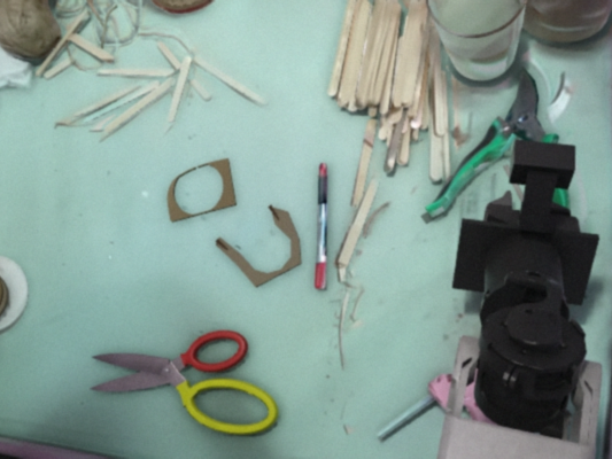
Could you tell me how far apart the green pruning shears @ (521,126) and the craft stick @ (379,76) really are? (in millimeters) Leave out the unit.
142
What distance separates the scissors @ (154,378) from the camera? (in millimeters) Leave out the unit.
770
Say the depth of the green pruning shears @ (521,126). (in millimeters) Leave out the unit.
733
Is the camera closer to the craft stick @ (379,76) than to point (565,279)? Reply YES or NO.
NO
